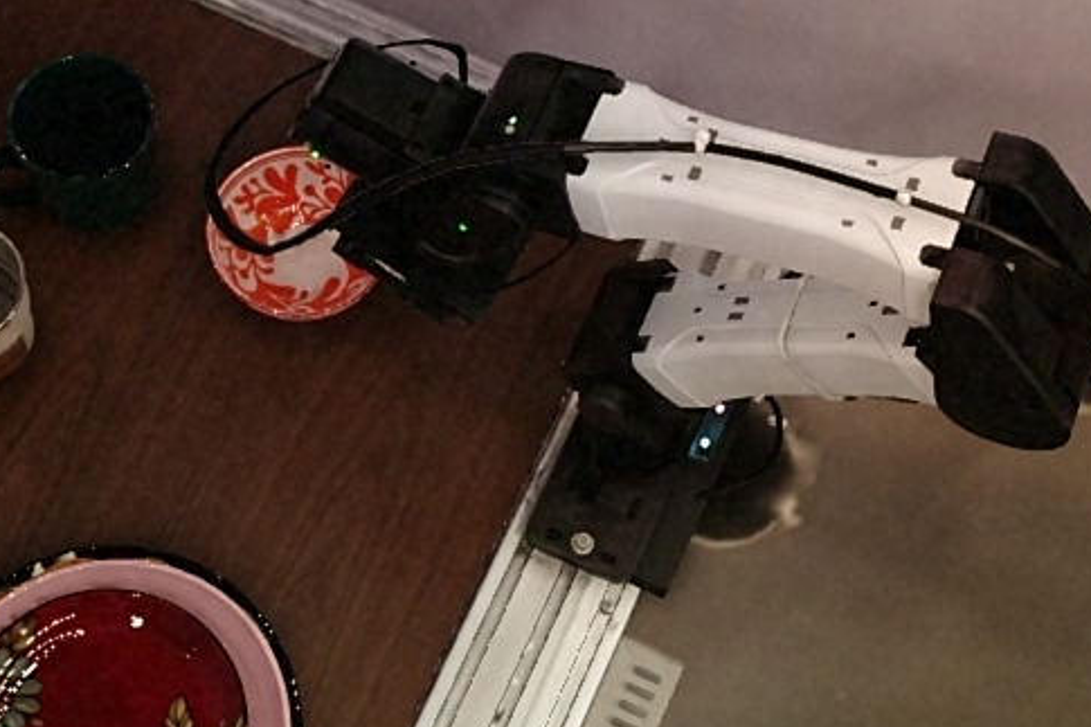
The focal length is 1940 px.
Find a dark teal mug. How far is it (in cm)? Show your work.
Position in the image: (111, 163)
Edge pixels: (49, 217), (98, 54)
Size in the image = √((98 − 49)² + (217 − 54)²) = 170 px
Real size ≈ 10.9 cm
Depth = focal length × real size ÷ size in the image = 1940 × 10.9 ÷ 170 = 124.4 cm
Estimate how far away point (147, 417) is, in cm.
119.5
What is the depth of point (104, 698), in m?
1.074
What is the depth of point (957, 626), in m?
1.184
